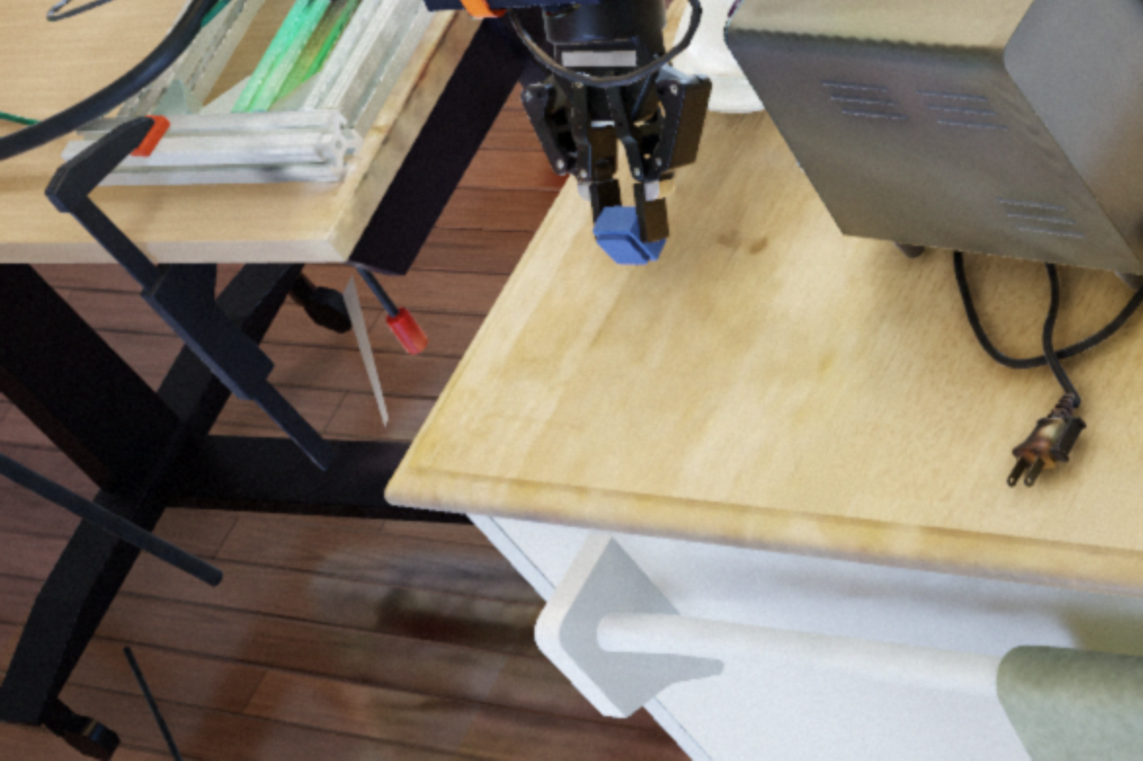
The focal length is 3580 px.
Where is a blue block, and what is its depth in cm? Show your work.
Pixel: (619, 244)
Edges: (602, 211), (652, 261)
Apparent size = √((652 - 602)² + (261 - 211)²) = 71 px
Real size ≈ 4.3 cm
Distance from the camera = focal length · real size / apparent size = 3580 · 4.3 / 71 = 216.8 cm
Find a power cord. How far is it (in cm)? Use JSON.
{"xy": [1056, 438], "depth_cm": 193.6}
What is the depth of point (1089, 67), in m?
1.906
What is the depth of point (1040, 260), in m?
2.011
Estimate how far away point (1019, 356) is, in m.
2.009
